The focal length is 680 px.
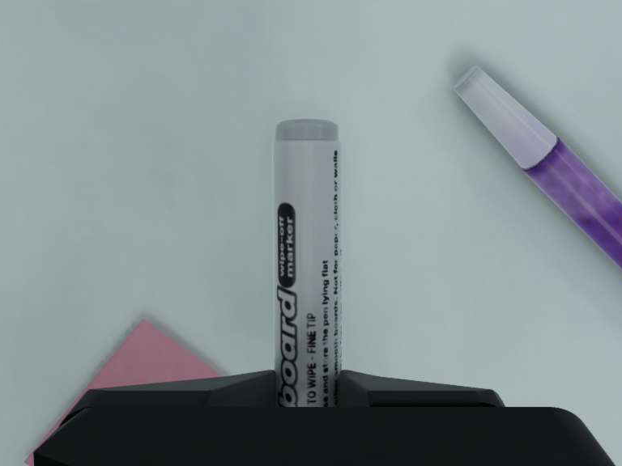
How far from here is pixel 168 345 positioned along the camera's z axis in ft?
0.80

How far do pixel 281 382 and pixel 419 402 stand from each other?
0.239 feet

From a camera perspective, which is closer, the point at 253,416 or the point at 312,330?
the point at 253,416

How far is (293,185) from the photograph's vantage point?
153 mm

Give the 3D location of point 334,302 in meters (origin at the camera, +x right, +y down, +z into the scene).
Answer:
(0.005, 0.016, 0.157)

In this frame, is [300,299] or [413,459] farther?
[300,299]

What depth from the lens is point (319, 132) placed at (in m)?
0.15

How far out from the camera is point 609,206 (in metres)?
0.21

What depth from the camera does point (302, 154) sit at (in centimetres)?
15.2

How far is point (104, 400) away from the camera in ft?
0.30

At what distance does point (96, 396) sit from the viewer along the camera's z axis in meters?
0.09

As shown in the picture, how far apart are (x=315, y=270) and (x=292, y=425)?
0.07 meters

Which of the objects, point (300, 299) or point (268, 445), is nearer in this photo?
point (268, 445)

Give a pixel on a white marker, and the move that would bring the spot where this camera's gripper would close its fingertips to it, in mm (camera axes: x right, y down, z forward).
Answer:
(319, 346), offset (2, -14, -14)

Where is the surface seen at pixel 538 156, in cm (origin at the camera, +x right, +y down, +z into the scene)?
(7.2, -2.4, 21.2)

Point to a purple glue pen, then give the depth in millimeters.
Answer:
(619, 238), 217 millimeters

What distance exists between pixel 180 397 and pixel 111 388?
0.01 metres

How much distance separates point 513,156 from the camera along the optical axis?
0.22m
